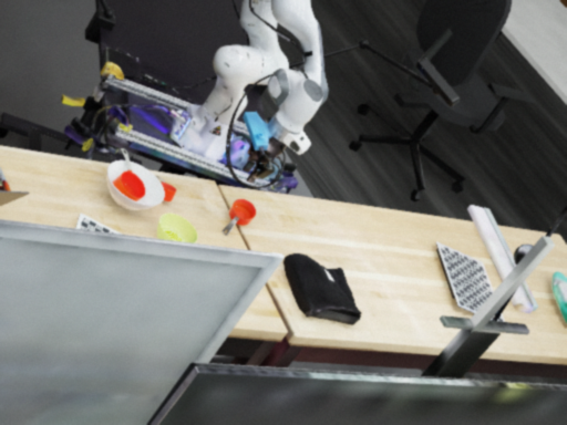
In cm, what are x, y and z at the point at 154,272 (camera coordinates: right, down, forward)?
(-29.9, 14.0, 363.7)

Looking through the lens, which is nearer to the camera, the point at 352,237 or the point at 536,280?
the point at 352,237

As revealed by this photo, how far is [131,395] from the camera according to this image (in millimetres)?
3950

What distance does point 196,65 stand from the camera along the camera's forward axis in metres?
5.206

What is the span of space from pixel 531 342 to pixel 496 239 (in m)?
0.459

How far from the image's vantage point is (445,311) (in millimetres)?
4801

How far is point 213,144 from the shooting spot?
186.69 inches

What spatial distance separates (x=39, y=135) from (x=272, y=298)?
70.23 inches

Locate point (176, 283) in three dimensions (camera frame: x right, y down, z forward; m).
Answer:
(-0.252, 0.168, 3.700)

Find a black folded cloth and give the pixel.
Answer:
(313, 288)

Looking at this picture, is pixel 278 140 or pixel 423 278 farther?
pixel 423 278

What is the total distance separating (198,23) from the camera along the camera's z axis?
5423 millimetres

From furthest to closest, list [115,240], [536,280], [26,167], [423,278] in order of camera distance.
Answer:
[536,280]
[423,278]
[26,167]
[115,240]

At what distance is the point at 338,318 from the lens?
4.421 m

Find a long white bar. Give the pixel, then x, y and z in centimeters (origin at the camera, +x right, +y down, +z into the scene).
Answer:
(492, 247), at (69.2, 11.6, 520.6)

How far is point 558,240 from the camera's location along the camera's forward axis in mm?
5549

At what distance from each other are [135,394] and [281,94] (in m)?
0.944

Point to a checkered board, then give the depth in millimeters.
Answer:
(471, 291), 4930 millimeters

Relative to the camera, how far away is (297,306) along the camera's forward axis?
4405mm

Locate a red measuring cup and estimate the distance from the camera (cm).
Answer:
(246, 214), 458.1 cm

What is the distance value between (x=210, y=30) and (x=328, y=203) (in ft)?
2.924
